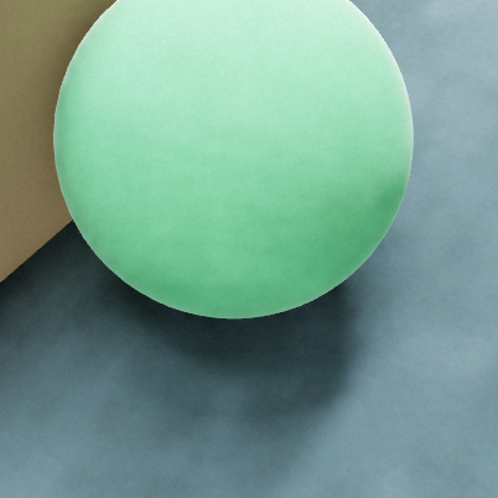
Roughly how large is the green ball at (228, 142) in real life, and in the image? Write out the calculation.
True size ≈ 5.8 cm
Opposite edges: (106, 265), (360, 11)
Size in the image = √((360 - 106)² + (265 - 11)²) = 359 px
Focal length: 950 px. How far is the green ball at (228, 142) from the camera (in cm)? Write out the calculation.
Distance = focal length × true size / size in the image = 950 × 5.8 / 359 = 15.3 cm
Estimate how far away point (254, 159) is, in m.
0.140
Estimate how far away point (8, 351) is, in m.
0.179
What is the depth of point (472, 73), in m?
0.234
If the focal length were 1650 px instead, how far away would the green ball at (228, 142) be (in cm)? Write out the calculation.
Distance = focal length × true size / size in the image = 1650 × 5.8 / 359 = 26.7 cm
